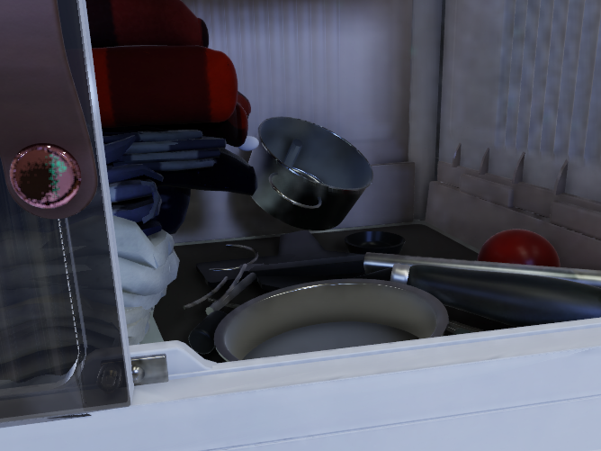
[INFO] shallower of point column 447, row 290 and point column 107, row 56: point column 107, row 56
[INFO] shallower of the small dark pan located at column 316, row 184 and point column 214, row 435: point column 214, row 435
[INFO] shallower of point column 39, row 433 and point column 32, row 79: point column 32, row 79
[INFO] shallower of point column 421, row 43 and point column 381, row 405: point column 381, row 405
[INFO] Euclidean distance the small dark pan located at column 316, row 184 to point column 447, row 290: 106 millimetres
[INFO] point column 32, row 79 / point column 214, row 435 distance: 103 millimetres
